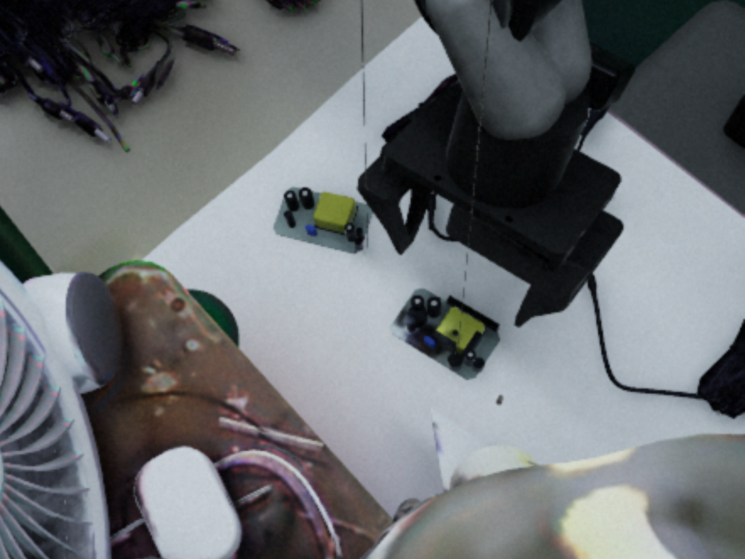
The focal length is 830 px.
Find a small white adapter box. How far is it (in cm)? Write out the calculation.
Pixel: (196, 534)
Endpoints: (148, 530), (226, 491)
Apparent size = √((226 − 148)² + (530 − 491)²) = 87 px
Actual size ≈ 4.5 cm
Depth = focal length × actual size / apparent size = 830 × 4.5 / 87 = 42.9 cm
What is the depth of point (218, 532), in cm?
43.0
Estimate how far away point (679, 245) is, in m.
0.541
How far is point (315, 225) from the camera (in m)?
0.578
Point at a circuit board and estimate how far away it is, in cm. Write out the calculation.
Pixel: (424, 328)
Endpoints: (405, 304), (489, 356)
Apparent size = √((489 − 405)² + (356 − 304)²) = 99 px
Actual size ≈ 6.5 cm
Depth = focal length × actual size / apparent size = 830 × 6.5 / 99 = 54.5 cm
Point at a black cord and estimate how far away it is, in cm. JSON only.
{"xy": [728, 375], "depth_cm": 50.1}
